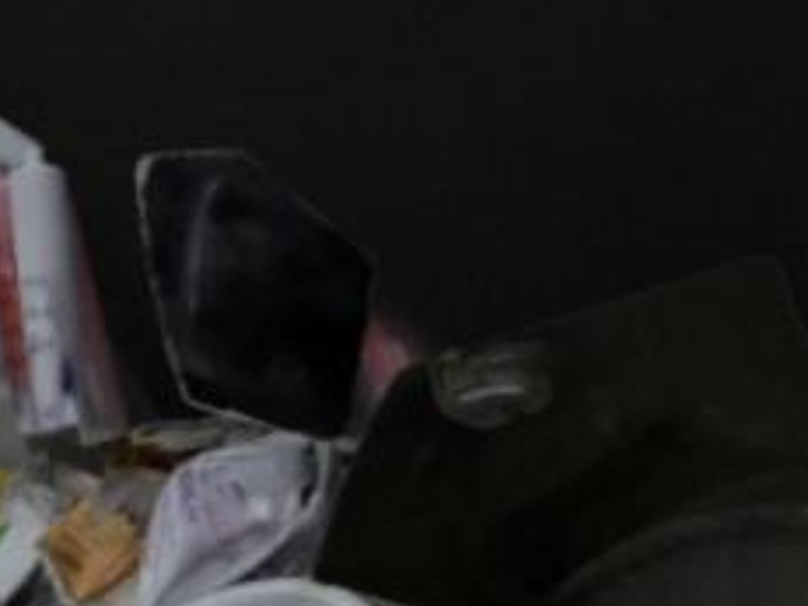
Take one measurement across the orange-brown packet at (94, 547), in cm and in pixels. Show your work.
Actual size ≈ 13.4 cm
Edges: (56, 581), (160, 490)
Size in the image = √((160 - 56)² + (581 - 490)²) = 138 px
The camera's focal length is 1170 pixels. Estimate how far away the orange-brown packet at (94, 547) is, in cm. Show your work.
Depth = focal length × actual size / size in the image = 1170 × 13.4 / 138 = 113.6 cm
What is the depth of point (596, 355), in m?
1.046
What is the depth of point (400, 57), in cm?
112.9
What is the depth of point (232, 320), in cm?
99.5
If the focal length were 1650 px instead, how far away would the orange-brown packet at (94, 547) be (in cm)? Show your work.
Depth = focal length × actual size / size in the image = 1650 × 13.4 / 138 = 160.2 cm
